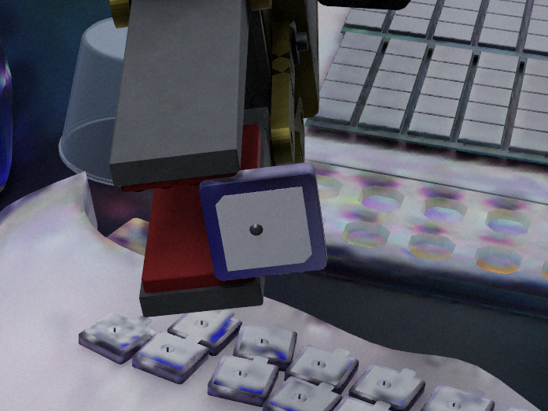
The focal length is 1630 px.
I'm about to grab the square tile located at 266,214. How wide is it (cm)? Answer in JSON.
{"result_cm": 2}
